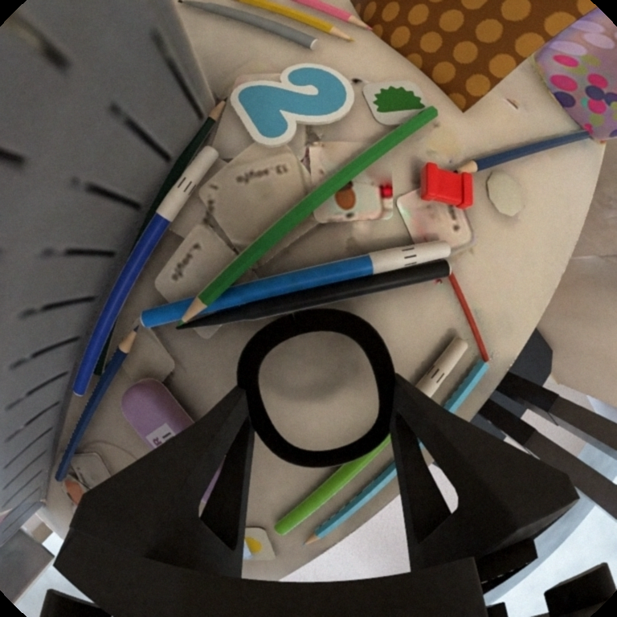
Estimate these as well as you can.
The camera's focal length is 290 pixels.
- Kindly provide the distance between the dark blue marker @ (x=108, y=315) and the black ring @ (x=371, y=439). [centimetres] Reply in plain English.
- Somewhere around 13.6 cm.
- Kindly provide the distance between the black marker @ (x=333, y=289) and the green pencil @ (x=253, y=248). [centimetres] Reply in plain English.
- Somewhere around 3.8 cm.
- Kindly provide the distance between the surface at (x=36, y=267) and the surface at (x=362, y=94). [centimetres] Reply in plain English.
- Somewhere around 17.4 cm.
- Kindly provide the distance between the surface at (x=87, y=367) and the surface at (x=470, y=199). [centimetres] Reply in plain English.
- Somewhere around 21.7 cm.
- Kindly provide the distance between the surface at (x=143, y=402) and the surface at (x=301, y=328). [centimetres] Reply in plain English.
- Somewhere around 9.4 cm.
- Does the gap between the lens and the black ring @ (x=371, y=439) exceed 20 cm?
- Nope
